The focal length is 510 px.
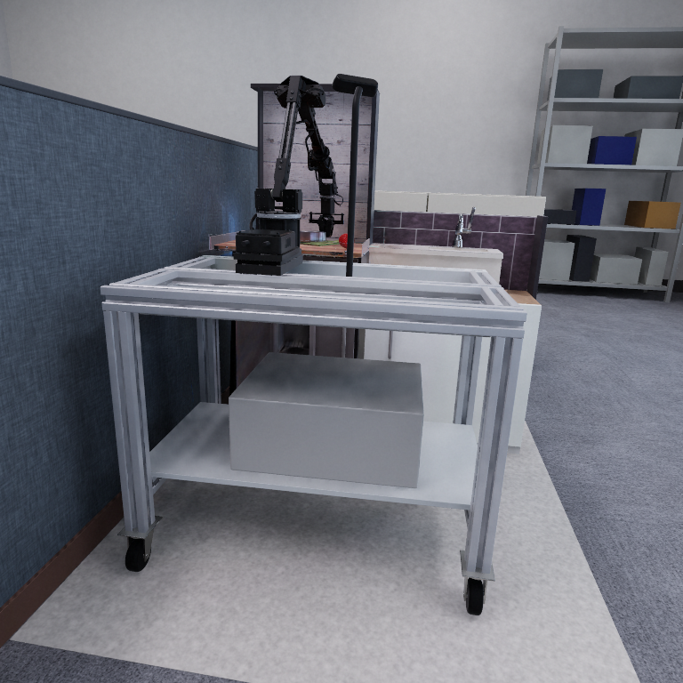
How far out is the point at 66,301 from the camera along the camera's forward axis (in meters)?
0.887

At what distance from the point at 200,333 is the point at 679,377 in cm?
198.2

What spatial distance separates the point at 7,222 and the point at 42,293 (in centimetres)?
12.6

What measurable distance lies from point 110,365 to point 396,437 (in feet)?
1.641

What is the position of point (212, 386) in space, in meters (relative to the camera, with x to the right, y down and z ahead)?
(-0.314, 0.110, 1.244)

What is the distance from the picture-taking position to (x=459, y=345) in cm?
136.8

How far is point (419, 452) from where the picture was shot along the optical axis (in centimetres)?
89.8

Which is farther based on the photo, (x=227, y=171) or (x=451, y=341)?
(x=227, y=171)

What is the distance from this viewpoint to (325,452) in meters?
0.921

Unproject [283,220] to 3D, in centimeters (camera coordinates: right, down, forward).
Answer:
(-12.0, -24.9, 105.2)

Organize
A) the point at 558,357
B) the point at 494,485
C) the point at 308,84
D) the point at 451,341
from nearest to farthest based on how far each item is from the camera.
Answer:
the point at 494,485 → the point at 308,84 → the point at 451,341 → the point at 558,357

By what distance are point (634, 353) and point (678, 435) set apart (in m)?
0.941

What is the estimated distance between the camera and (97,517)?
101.5 centimetres

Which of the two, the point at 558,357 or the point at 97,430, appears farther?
the point at 558,357

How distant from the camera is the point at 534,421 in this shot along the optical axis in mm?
1657

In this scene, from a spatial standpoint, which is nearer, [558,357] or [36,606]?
[36,606]

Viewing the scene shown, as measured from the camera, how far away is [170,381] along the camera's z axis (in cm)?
129.3

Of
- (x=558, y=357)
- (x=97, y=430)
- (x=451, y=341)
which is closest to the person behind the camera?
(x=97, y=430)

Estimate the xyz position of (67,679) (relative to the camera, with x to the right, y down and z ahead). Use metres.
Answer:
(-0.401, 0.495, 0.745)

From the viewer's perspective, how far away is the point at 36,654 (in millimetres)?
784

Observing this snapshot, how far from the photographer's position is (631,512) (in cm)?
119.2

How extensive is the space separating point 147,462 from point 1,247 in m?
0.425

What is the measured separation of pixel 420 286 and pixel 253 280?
31.7 cm
